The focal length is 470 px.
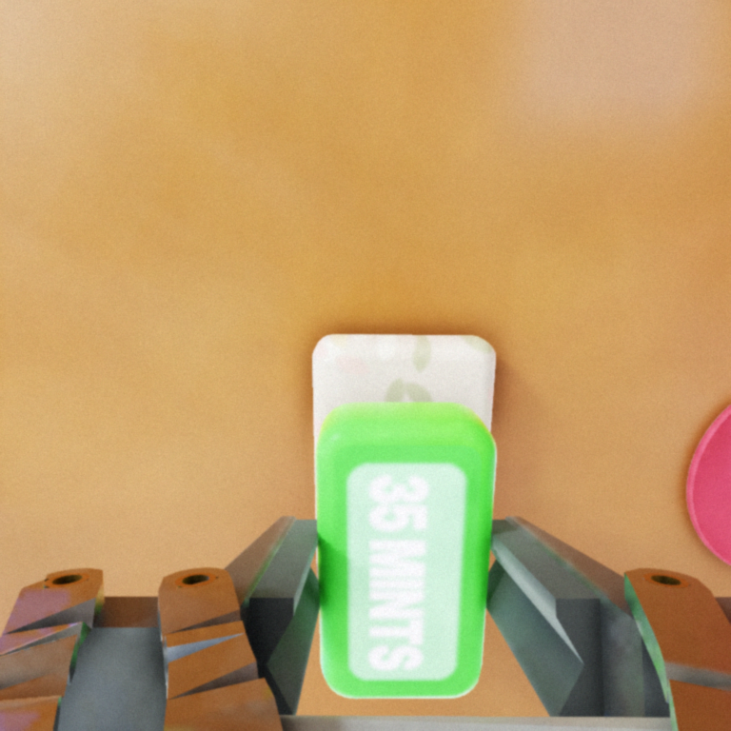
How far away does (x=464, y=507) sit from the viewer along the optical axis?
0.113m

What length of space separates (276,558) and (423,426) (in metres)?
0.043

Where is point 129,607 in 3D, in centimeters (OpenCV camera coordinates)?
(-3.7, 3.8, 7.3)

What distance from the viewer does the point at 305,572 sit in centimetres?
9.4

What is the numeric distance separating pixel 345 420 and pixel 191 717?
0.247ft

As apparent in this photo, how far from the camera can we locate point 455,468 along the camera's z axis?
0.364 ft

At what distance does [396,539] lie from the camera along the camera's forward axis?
115 mm

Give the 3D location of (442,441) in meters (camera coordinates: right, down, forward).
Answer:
(0.018, 0.018, 0.110)

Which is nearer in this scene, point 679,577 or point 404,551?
point 679,577

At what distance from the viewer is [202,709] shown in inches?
1.64

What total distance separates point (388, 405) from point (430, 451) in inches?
0.74

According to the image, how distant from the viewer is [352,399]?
0.503ft

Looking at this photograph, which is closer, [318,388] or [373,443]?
[373,443]

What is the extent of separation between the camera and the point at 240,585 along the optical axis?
8.2 cm

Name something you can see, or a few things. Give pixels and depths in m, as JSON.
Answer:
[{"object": "small green block", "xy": [386, 594], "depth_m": 0.119}]

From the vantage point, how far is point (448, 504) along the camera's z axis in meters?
0.113

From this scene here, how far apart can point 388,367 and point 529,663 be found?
0.086 metres

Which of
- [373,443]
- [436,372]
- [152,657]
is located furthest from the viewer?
[436,372]
